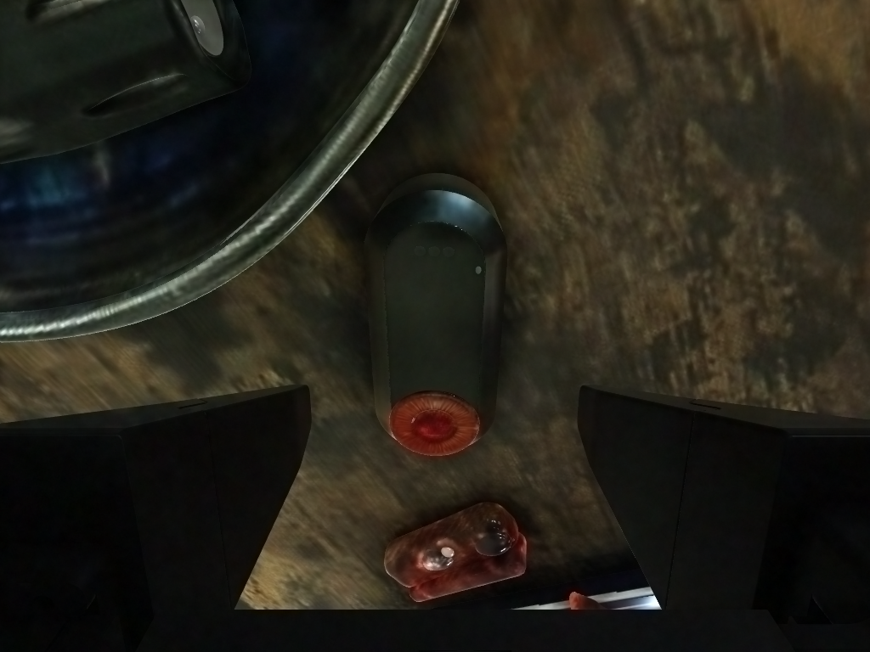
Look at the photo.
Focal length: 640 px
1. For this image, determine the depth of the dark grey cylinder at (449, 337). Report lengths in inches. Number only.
7.2
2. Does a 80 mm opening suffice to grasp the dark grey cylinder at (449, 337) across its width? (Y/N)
Y.
